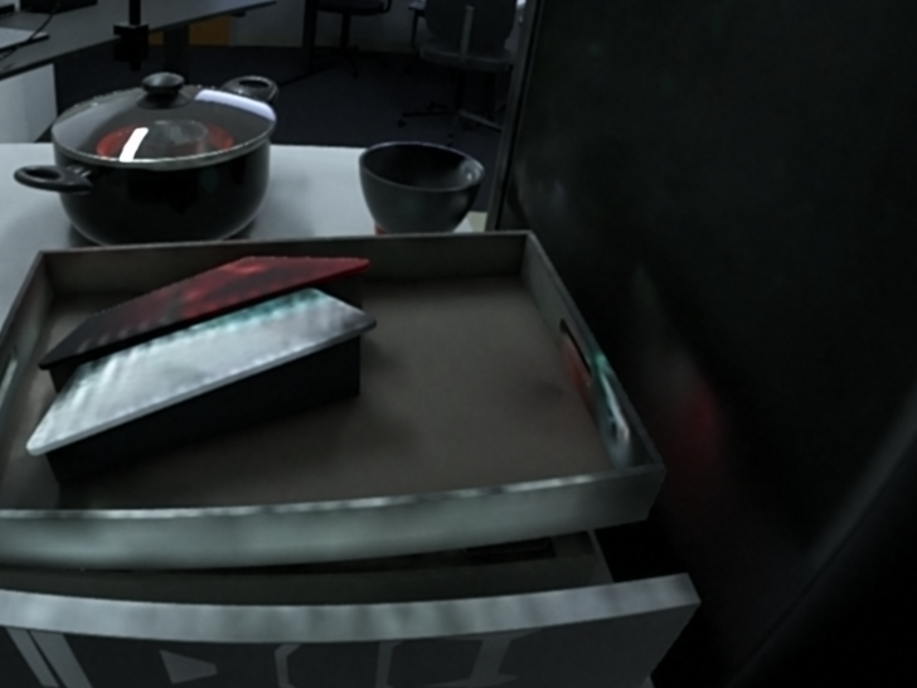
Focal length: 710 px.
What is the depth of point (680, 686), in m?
0.45
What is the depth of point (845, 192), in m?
0.33
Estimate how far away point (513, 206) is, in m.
0.89
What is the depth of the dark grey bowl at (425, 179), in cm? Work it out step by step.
Actual span: about 11.8 cm
Edges: (361, 188), (479, 188)
Apparent span = 479 - 361 = 118 px
Depth = focal length * actual span / apparent span = 710 * 11.8 / 118 = 71.0 cm
